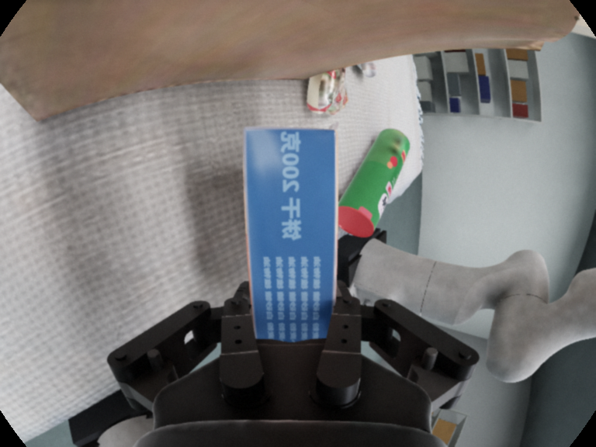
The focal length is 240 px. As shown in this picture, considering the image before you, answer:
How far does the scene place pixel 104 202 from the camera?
13.8 cm

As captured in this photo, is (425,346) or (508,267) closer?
(425,346)

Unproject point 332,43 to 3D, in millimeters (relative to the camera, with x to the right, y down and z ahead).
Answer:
(24, -127, 137)

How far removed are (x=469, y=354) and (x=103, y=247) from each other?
0.733 ft

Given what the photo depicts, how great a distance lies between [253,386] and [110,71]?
0.157 meters

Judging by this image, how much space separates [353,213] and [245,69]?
0.745 feet

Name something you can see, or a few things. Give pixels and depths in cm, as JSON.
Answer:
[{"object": "green chips can", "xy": [375, 192], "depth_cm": 33.0}]

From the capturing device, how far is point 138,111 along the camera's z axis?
0.144m

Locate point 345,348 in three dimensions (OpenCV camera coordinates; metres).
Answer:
(0.015, 0.040, 0.070)

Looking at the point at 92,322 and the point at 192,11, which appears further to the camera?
the point at 92,322

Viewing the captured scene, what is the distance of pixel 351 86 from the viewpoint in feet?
1.134

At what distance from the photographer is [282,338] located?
12.1cm

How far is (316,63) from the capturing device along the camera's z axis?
0.618 ft

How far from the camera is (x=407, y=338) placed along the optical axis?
0.276ft

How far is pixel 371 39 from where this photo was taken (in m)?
0.131

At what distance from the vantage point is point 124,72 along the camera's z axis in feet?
0.312

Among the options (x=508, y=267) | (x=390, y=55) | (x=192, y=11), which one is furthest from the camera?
(x=508, y=267)

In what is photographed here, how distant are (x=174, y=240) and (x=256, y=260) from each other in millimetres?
113
